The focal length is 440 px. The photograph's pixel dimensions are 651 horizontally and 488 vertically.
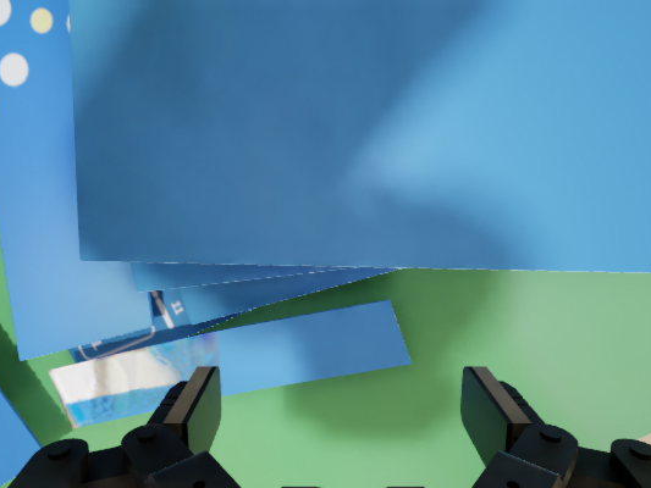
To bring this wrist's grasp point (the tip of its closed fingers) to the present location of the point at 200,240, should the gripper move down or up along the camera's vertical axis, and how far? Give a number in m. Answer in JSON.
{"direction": "up", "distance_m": 0.052}

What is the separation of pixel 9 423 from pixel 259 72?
0.262 m

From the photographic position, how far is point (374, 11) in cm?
20.4

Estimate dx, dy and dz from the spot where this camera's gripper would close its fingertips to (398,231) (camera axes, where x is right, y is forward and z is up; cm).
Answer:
(3.1, 5.9, 5.7)

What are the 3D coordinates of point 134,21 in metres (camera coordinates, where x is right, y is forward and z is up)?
(-0.087, 0.202, 0.102)

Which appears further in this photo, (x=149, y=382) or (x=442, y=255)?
(x=149, y=382)

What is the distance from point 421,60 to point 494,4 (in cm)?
4.1

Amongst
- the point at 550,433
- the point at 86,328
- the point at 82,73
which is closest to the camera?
the point at 550,433

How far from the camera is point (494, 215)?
0.221 m

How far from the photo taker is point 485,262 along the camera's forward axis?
225 millimetres

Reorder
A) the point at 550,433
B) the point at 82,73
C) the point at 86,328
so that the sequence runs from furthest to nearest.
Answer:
the point at 86,328, the point at 82,73, the point at 550,433

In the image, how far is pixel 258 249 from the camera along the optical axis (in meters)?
0.221

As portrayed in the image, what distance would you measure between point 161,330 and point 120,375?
0.124 feet

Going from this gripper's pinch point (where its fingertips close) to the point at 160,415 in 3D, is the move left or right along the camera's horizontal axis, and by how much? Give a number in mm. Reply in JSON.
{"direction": "left", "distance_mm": 53}

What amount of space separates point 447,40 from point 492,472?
0.604 feet

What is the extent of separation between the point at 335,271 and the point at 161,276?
3.95 inches

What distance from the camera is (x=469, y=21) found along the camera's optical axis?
0.206 metres

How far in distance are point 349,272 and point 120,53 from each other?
166mm

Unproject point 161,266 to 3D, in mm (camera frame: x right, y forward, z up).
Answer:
(-92, 249, -13)

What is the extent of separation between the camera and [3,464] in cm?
28.1

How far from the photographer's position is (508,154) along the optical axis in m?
0.217

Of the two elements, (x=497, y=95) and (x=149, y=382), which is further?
(x=149, y=382)

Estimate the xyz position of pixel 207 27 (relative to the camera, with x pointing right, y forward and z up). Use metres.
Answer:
(-0.054, 0.204, 0.099)

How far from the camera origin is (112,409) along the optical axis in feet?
0.882

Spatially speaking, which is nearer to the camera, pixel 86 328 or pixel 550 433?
pixel 550 433

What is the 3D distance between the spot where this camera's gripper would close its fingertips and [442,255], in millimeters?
93

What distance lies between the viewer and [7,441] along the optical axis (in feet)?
0.909
